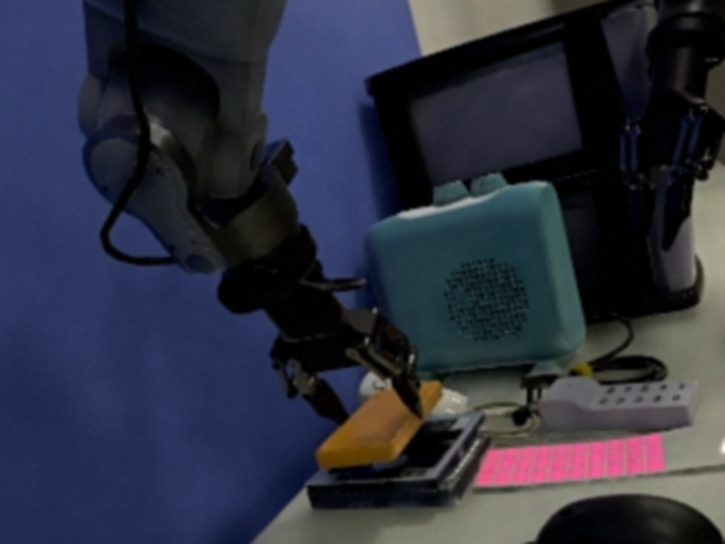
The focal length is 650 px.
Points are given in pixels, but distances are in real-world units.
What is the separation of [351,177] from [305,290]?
1.533 feet

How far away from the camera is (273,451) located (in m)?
0.617

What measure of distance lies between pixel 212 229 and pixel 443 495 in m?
0.272

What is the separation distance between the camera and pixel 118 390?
18.98 inches

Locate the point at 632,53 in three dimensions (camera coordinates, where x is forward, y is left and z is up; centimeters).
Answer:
(79.5, -33.0, 25.5)

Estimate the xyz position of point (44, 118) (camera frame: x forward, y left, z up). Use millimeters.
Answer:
(491, 213, 98)

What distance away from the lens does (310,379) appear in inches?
21.44

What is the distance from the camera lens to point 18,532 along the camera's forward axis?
0.392 meters

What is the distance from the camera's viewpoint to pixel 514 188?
73.2cm

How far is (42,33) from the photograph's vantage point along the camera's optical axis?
50.9 cm

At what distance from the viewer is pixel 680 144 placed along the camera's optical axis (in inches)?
21.85

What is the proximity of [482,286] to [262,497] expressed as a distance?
0.339 m

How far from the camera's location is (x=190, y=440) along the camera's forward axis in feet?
1.736
